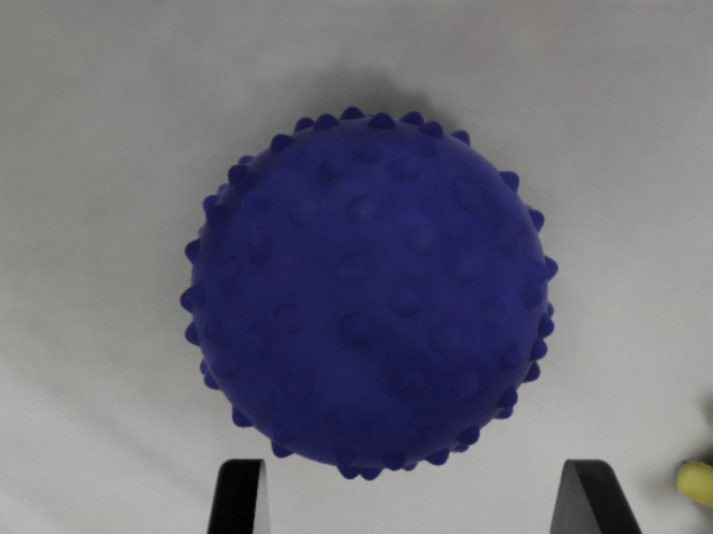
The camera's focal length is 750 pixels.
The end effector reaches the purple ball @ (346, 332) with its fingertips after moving 1 cm left, 2 cm up and 2 cm forward.
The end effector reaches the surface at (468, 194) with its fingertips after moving 1 cm right, 3 cm up and 4 cm forward.
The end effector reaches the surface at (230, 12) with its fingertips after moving 4 cm left, 6 cm up and 10 cm forward.
